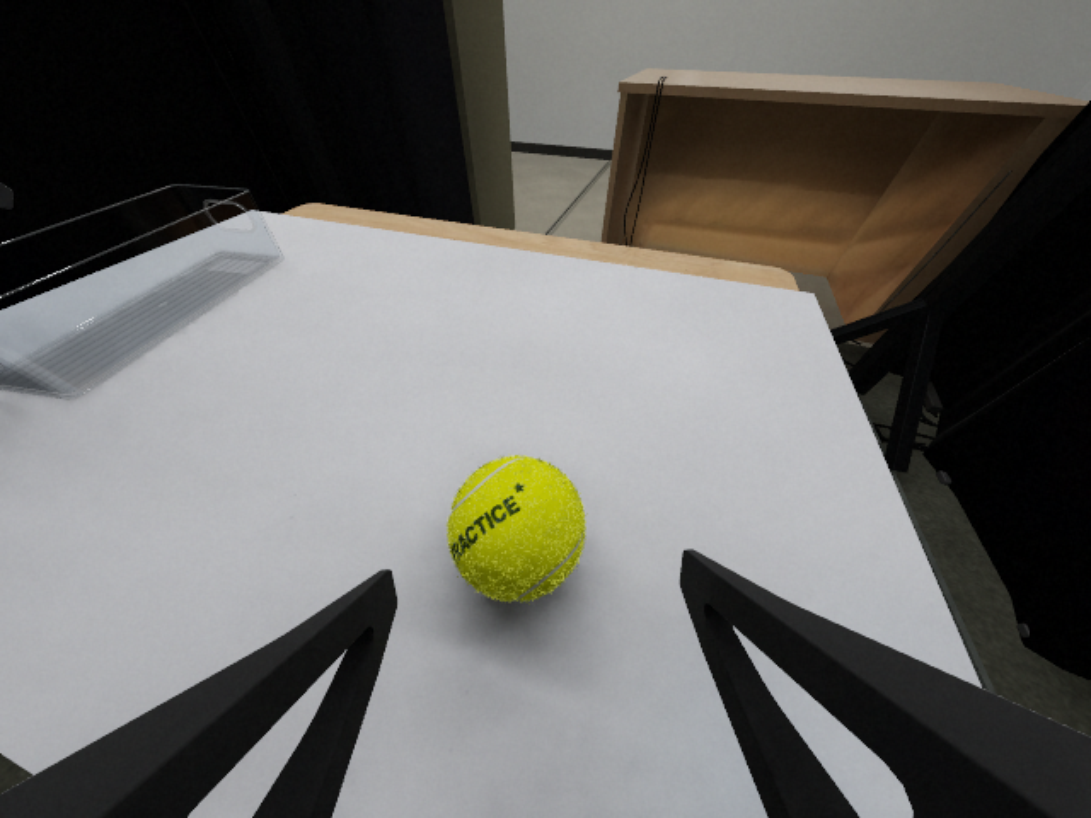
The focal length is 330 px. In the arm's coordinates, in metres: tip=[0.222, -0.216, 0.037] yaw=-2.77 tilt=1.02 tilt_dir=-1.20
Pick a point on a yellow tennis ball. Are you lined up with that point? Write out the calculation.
Yellow tennis ball: pixel (502, 539)
Spot straight below the gripper: (539, 620)
Offset right in the picture: about -0.013 m
Offset up in the picture: about 0.019 m
Picture right, in the arm's axes = (cos(yaw), sin(yaw)) = (cos(-2.77), sin(-2.77)) = (-0.932, -0.363)
Picture up, in the arm's axes = (-sin(yaw), cos(yaw)) = (0.363, -0.932)
Move = offset right * picture right + offset up * picture up = -0.013 * (-0.932, -0.363) + 0.019 * (0.363, -0.932) = (0.019, -0.013) m
Target = tip + move = (0.222, -0.216) + (0.019, -0.013) = (0.241, -0.229) m
Length of the move = sqrt(0.019^2 + (-0.013)^2) = 0.023 m
Lined up (within 0.02 m)? 0.023 >= 0.02, so no
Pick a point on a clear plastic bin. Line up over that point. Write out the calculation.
Clear plastic bin: pixel (113, 268)
Spot straight below the gripper: (539, 620)
Offset right in the picture: about -0.332 m
Offset up in the picture: about 0.244 m
Picture right, in the arm's axes = (cos(yaw), sin(yaw)) = (cos(-2.77), sin(-2.77)) = (-0.932, -0.363)
Picture up, in the arm's axes = (-sin(yaw), cos(yaw)) = (0.363, -0.932)
Move = offset right * picture right + offset up * picture up = -0.332 * (-0.932, -0.363) + 0.244 * (0.363, -0.932) = (0.398, -0.107) m
Target = tip + move = (0.222, -0.216) + (0.398, -0.107) = (0.620, -0.323) m
Length of the move = sqrt(0.398^2 + (-0.107)^2) = 0.412 m
Lined up to begin with (within 0.02 m)? 0.412 >= 0.02, so no
